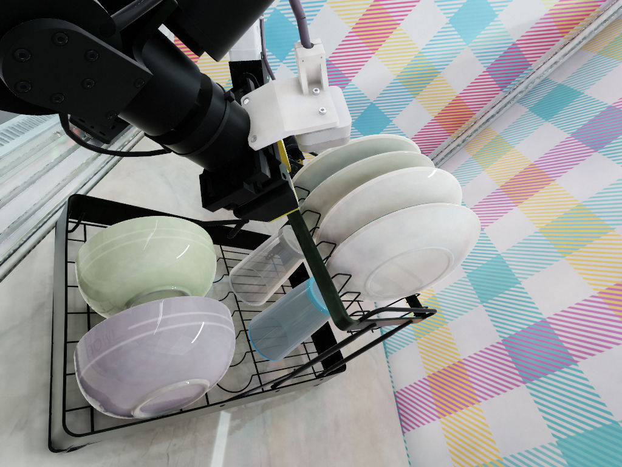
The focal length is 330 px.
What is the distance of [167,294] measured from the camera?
0.370 metres

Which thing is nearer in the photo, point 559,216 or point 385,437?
point 385,437

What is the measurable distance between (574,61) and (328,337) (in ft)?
3.071

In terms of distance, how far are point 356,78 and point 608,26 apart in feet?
2.048

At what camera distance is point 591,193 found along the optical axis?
646 mm

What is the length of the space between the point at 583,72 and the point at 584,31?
0.117 m

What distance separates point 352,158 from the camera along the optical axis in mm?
406

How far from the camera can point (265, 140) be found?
0.790 ft

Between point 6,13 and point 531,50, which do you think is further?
point 531,50

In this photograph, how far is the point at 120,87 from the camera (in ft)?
0.499

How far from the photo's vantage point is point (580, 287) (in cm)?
57.8

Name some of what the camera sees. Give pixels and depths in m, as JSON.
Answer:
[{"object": "white plate", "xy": [384, 246], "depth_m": 0.349}, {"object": "clear glass", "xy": [259, 286], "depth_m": 0.543}, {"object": "black dish rack", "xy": [330, 364], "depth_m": 0.593}, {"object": "purple bowl", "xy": [132, 368], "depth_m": 0.281}, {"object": "translucent blue cup", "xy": [302, 309], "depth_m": 0.470}]

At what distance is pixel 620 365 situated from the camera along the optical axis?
48.6 centimetres

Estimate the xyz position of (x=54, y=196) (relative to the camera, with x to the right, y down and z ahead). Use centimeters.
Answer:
(-38.5, -5.6, 49.4)

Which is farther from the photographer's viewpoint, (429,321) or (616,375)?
(429,321)

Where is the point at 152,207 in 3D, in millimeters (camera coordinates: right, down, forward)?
(-287, -47, 594)

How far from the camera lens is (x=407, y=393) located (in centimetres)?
72.9

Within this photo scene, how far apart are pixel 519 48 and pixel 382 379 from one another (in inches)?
36.30
